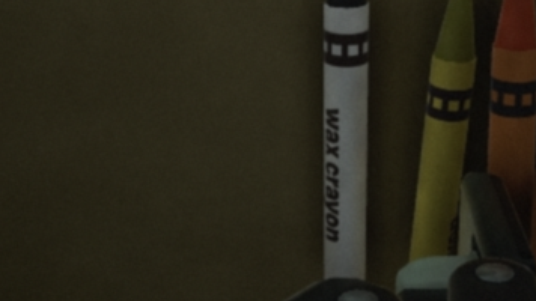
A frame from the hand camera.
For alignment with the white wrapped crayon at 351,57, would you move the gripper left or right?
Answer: Left, as far as I can tell.
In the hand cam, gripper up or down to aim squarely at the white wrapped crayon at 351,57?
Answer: Move the hand up.
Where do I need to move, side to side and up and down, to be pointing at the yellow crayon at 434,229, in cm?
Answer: Adjust 1.3 centimetres to the left and 0.5 centimetres down.
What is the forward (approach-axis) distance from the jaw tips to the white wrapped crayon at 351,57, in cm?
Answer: That'd be 0.9 centimetres.
